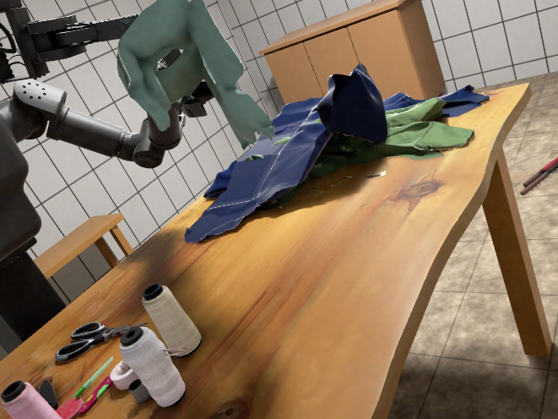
I'm trying to tell which is farther from the camera, the navy cloth at (x=258, y=185) or the white thread cone at (x=135, y=349). The navy cloth
Report the depth value at the point at (x=331, y=149). ~52.8 in
Report the depth value at the mint fabric at (x=189, y=69). ~30.2 in
What's the length of the vector from the point at (x=165, y=401) to the white thread cone at (x=135, y=349)? ~4.0 in
